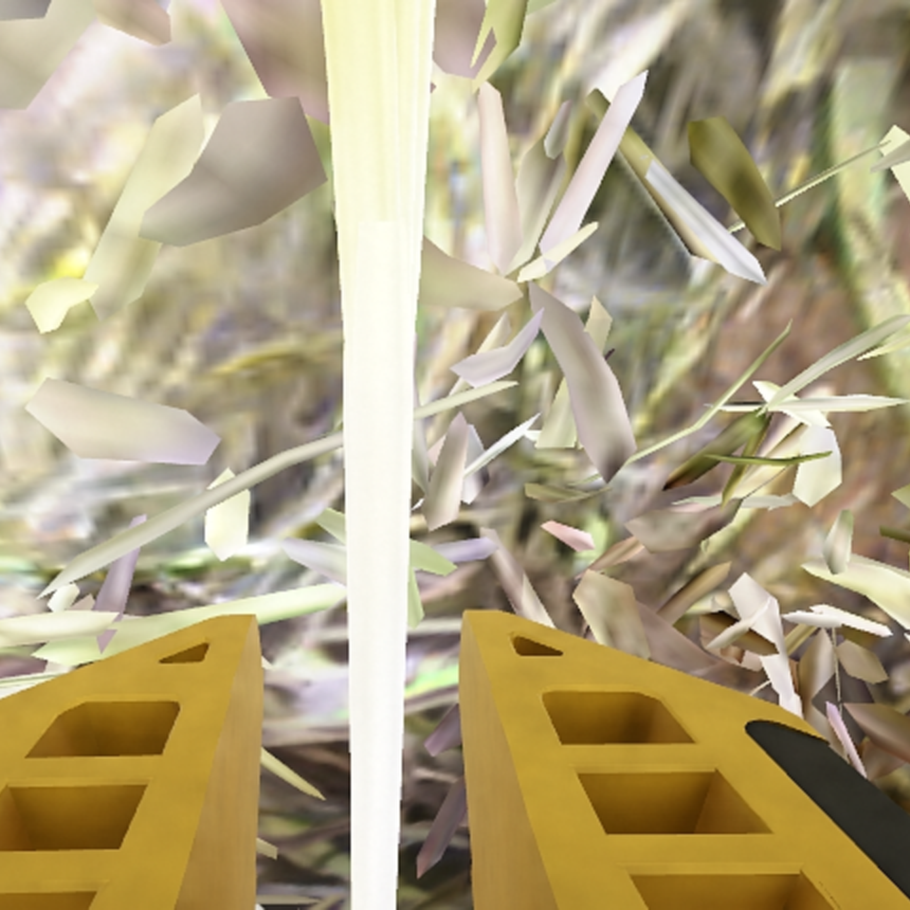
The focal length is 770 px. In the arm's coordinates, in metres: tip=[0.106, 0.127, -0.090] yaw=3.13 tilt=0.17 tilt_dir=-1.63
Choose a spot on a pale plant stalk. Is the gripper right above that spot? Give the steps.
Pale plant stalk: pixel (357, 59)
Going straight down, the gripper lands at: (359, 600)
Gap right in the image ≈ 0.000 m
Gap up in the image ≈ 0.063 m
Image right, in the arm's axes = (cos(yaw), sin(yaw)) = (cos(3.13), sin(3.13)) = (-1.000, 0.012)
Image up, in the arm's axes = (-sin(yaw), cos(yaw)) = (-0.012, -1.000)
Move = gap right * image right + gap up * image up = 0.000 * (-1.000, 0.012) + 0.063 * (-0.012, -1.000) = (-0.001, -0.063) m
Target = tip + move = (0.106, 0.127) + (-0.001, -0.063) = (0.105, 0.064) m
Distance to move = sqrt((-0.001)^2 + (-0.063)^2) = 0.063 m
Lined up (within 0.02 m)? 0.063 >= 0.02, so no
